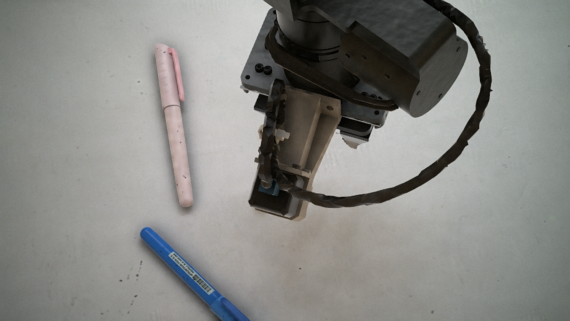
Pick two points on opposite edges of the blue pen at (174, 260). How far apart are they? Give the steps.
Actual size ≈ 7.9 cm
Edges: (142, 229), (215, 300)
Apparent size = √((215 - 142)² + (300 - 229)²) = 102 px
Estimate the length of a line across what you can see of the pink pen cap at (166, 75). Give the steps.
Actual size ≈ 1.7 cm
Edges: (158, 77), (180, 74)
Apparent size = √((180 - 158)² + (77 - 74)²) = 22 px
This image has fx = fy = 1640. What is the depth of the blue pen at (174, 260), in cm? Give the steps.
Depth = focal length × actual size / apparent size = 1640 × 7.9 / 102 = 127.0 cm
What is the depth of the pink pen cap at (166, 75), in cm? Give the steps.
Depth = focal length × actual size / apparent size = 1640 × 1.7 / 22 = 126.7 cm
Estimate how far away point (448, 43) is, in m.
0.984
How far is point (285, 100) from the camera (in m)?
1.082
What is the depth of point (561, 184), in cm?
123.4
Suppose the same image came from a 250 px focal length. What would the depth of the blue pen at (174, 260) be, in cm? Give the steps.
Depth = focal length × actual size / apparent size = 250 × 7.9 / 102 = 19.4 cm
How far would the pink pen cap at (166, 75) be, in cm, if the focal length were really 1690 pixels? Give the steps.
Depth = focal length × actual size / apparent size = 1690 × 1.7 / 22 = 130.6 cm
